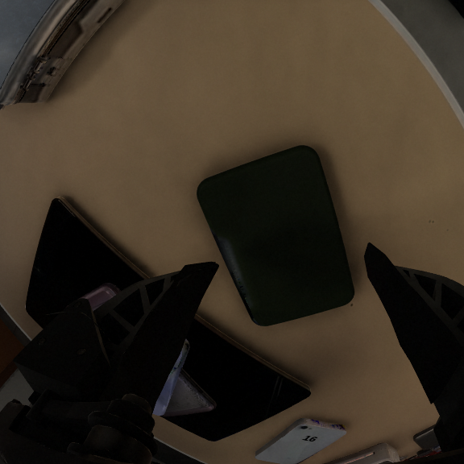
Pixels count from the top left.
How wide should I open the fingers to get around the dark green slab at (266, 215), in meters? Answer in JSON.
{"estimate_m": 0.064}

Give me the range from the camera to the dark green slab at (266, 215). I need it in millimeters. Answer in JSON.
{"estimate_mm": 135}

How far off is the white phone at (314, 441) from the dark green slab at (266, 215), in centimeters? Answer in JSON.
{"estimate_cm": 24.8}

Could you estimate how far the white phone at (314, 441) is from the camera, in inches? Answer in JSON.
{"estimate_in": 8.6}

